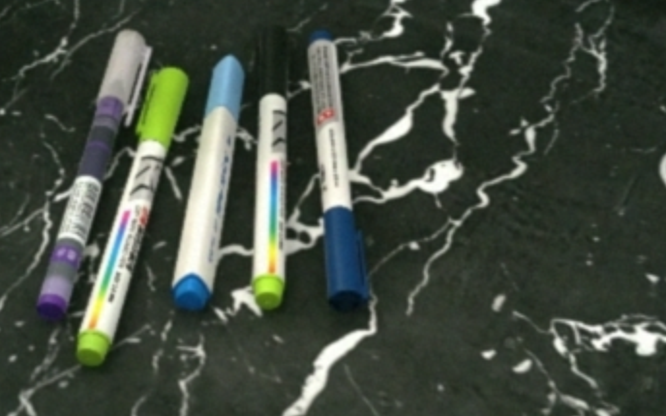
camera range to the green pen cap at (159,113) - 596 millimeters.
the white pen at (275,107) z distance from camera - 604 millimeters.
depth of the dark blue pen cap at (347,269) - 546 millimeters.
